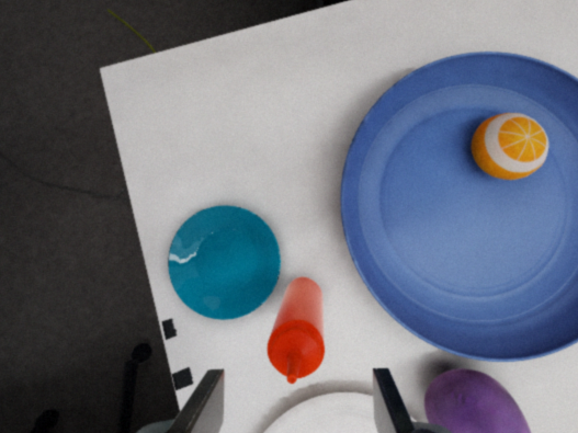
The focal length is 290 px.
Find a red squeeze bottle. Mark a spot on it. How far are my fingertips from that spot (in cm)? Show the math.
Where the fingertips would meet: at (301, 380), depth ≈ 12.8 cm
Red squeeze bottle: at (301, 312), depth ≈ 18.9 cm
Ahead = object depth - fingertip depth = 18.9 - 12.8 = 6.1 cm
Right of the fingertips ≈ -0.3 cm
Down from the fingertips ≈ -0.3 cm
Distance = √(ahead² + right² + down²) = √(6.1² + (-0.3)² + (-0.3)²) = 6.1 cm
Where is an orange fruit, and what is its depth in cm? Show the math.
Position in the image: (514, 156)
Edge pixels: (510, 112), (510, 179)
Span in pixels = 179 - 112 = 67 px
Actual span ≈ 5.5 cm
Depth = focal length × actual span / span in pixels = 290 × 5.5 / 67 = 23.8 cm
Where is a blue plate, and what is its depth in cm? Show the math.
Position in the image: (569, 247)
Edge pixels: (495, 51), (495, 361)
Span in pixels = 361 - 51 = 310 px
Actual span ≈ 25.6 cm
Depth = focal length × actual span / span in pixels = 290 × 25.6 / 310 = 23.9 cm
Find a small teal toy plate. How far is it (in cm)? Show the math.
Position in the image: (215, 254)
Edge pixels: (224, 204), (224, 320)
Span in pixels = 320 - 204 = 116 px
Actual span ≈ 10.0 cm
Depth = focal length × actual span / span in pixels = 290 × 10.0 / 116 = 25.0 cm
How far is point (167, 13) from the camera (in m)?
1.087
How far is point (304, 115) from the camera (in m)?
0.278
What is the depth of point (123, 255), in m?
1.025
